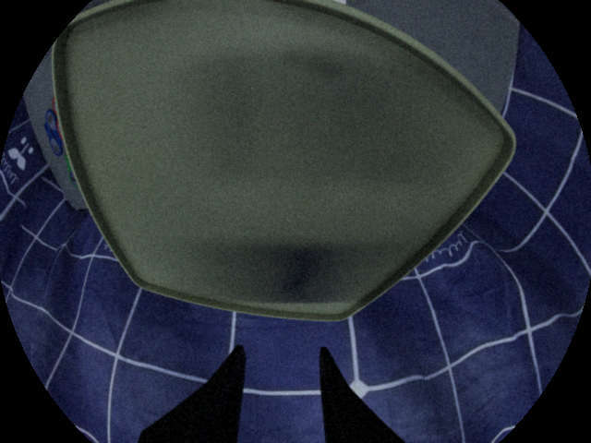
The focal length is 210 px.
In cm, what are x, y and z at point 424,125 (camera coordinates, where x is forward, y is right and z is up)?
(5.9, 4.6, 3.4)

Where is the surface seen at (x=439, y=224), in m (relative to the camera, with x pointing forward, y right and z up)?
(0.095, 0.079, -0.002)

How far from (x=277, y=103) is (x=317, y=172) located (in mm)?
29

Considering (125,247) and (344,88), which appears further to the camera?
(125,247)

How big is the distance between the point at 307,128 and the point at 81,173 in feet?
0.378

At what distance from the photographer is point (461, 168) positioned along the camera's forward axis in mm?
70

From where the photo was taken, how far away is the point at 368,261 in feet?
0.388

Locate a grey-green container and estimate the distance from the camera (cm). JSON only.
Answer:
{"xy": [223, 132], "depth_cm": 6.3}

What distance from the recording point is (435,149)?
0.065 meters

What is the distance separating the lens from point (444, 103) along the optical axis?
0.169 ft

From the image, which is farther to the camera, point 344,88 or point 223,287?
point 223,287

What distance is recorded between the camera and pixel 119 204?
0.084 meters

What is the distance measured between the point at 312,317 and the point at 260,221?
12.6 cm

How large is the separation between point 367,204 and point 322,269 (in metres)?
0.054

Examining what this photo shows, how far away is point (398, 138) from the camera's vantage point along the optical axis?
64 millimetres

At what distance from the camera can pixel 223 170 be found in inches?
2.91

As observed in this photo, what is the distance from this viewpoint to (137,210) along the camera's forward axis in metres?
0.088
